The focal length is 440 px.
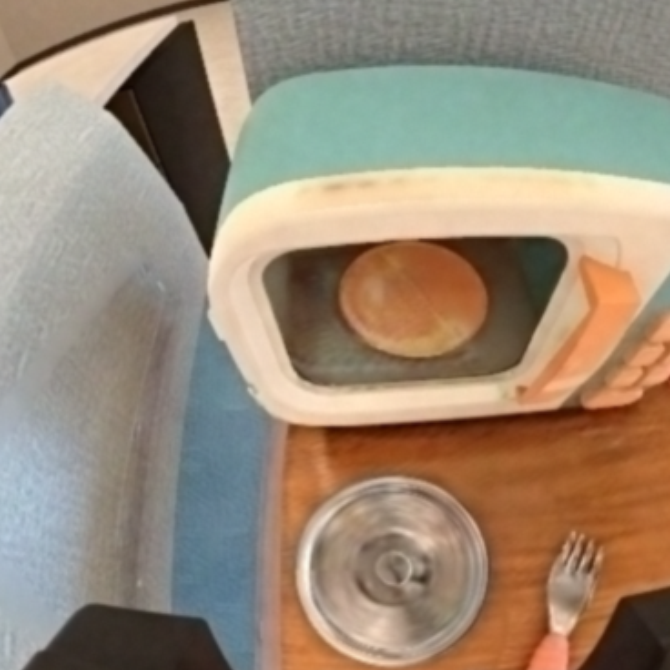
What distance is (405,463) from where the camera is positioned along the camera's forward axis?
219 millimetres

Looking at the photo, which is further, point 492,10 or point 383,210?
point 492,10

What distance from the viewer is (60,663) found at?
32 millimetres

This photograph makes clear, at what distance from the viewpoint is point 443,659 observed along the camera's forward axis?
162 millimetres

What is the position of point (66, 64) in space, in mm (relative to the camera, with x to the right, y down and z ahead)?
(-619, -643, 771)

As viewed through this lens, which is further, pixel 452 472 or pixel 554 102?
pixel 452 472

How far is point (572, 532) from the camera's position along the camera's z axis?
0.182 meters

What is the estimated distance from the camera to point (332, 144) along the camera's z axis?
0.121m

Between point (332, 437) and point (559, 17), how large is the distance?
0.803 ft

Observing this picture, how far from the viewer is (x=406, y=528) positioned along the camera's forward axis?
0.195 m

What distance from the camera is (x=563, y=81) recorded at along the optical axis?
0.468 feet

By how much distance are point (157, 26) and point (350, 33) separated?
939 mm

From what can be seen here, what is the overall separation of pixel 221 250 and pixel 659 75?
0.777 ft

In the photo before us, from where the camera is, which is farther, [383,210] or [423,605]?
[423,605]

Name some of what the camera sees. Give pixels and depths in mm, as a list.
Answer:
- fork (570, 583): 172 mm
- silver pot lid (417, 572): 183 mm
- teal toy microwave (583, 201): 104 mm

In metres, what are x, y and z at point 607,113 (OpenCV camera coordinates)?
(0.095, -0.086, 0.128)

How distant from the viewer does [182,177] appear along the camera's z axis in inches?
41.85

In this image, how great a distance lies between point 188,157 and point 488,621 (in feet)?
3.949
